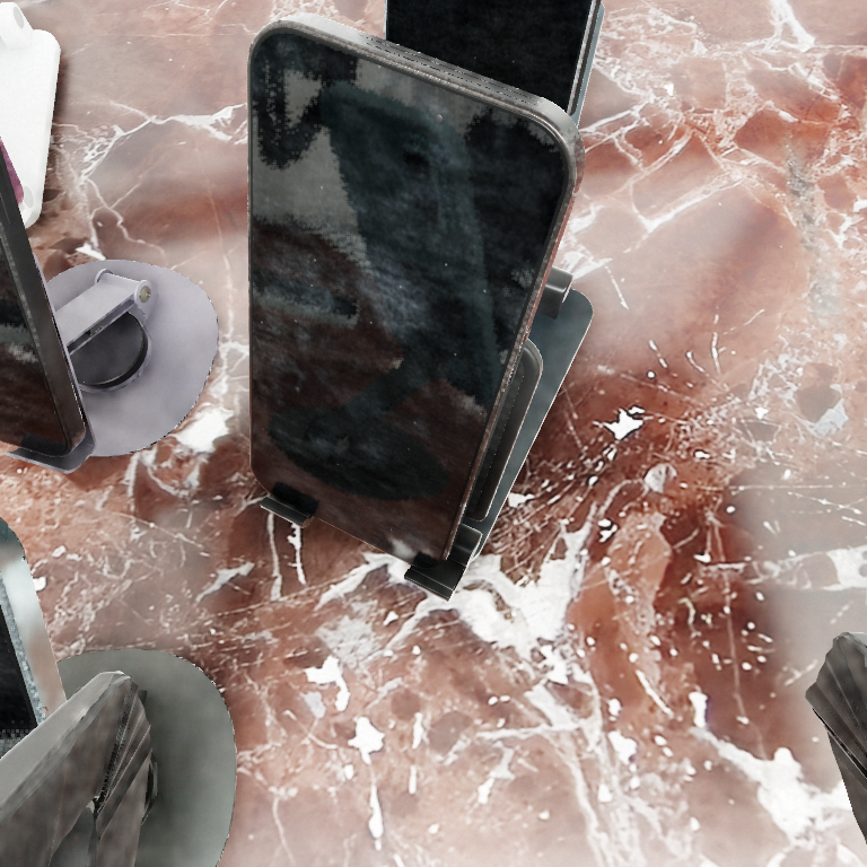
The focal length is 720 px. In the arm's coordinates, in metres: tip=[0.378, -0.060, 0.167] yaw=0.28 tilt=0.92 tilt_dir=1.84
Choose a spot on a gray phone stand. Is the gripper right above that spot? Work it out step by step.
Gray phone stand: pixel (143, 327)
Spot straight below the gripper: (459, 696)
Error right in the picture ≈ -0.115 m
Error up in the picture ≈ 0.140 m
Picture right, in the arm's axes = (cos(yaw), sin(yaw)) = (cos(0.28), sin(0.28)) = (0.961, 0.276)
Picture up, in the arm's axes = (-sin(yaw), cos(yaw)) = (-0.276, 0.961)
Move = error right × picture right + error up × picture up = -0.115 × (0.961, 0.276) + 0.140 × (-0.276, 0.961) = (-0.149, 0.103) m
New position = tip + move = (0.378, -0.060) + (-0.149, 0.103) = (0.229, 0.043) m
Distance to move = √((-0.149)² + 0.103²) = 0.181 m
Lined up (within 0.02 m)? 0.181 ≥ 0.02, so no
